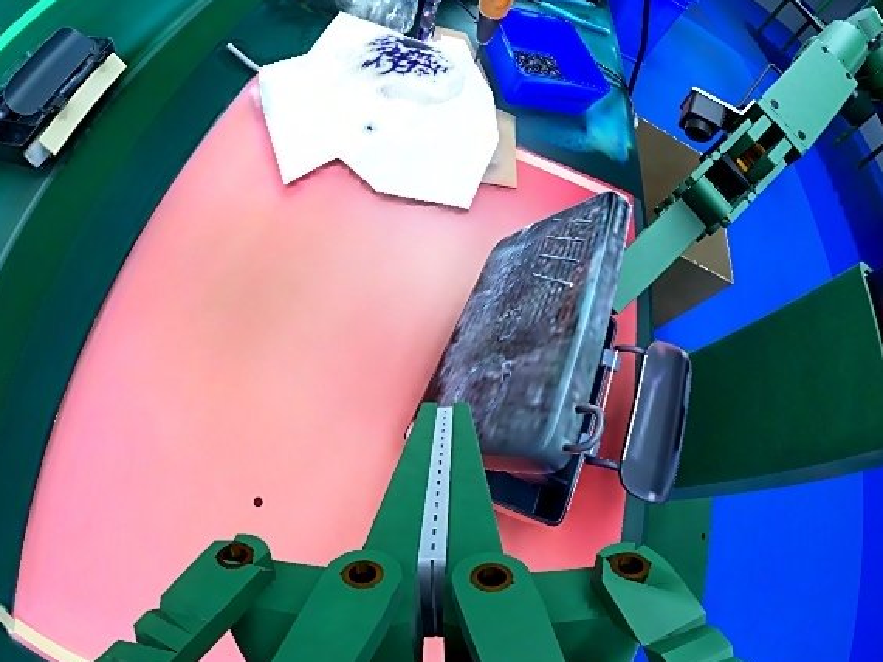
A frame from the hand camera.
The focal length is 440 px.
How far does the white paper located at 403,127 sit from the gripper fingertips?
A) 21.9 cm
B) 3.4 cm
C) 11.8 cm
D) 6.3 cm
A
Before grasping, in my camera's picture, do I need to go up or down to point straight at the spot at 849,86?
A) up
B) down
A
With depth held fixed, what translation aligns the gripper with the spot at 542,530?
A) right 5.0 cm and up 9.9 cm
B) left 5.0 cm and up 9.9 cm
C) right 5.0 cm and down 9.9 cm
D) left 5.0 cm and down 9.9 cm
C
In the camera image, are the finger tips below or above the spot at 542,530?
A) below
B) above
B
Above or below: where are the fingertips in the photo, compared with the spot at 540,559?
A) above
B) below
A
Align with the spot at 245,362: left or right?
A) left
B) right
A
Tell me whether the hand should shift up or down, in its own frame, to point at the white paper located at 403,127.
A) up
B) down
A
